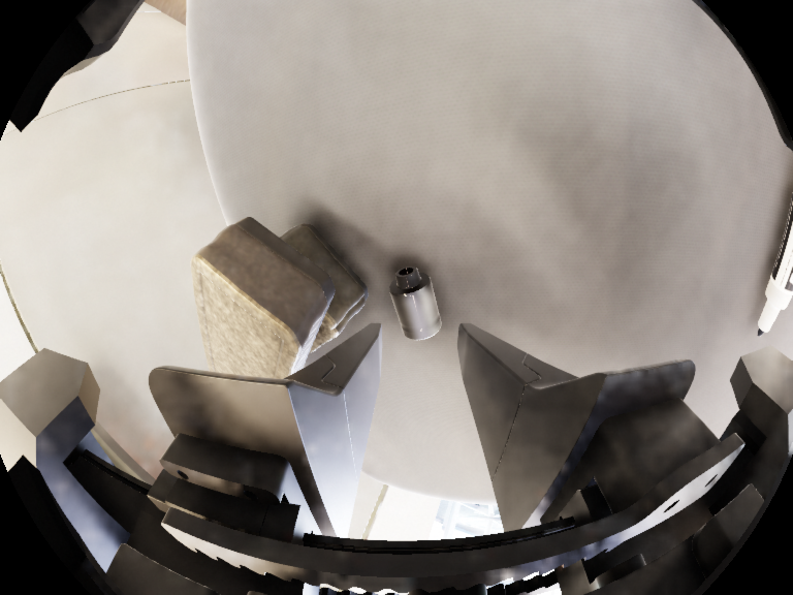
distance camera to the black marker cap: 12 cm.
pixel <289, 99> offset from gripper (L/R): Left: 5 cm.
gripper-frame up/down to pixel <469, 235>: Up: 4 cm.
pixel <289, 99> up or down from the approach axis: Up.
